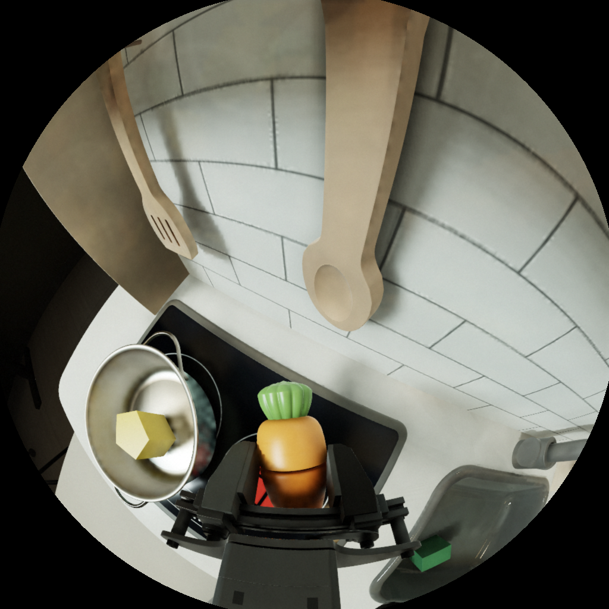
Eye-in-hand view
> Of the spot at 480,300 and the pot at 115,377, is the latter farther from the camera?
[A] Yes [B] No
A
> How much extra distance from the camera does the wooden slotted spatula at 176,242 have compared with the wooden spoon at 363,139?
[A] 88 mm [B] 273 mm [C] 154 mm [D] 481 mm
A
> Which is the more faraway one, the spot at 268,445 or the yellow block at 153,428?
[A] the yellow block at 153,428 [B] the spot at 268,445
A
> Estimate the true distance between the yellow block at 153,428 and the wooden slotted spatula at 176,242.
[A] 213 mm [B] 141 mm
B
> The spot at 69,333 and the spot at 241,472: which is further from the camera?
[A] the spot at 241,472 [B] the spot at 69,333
B
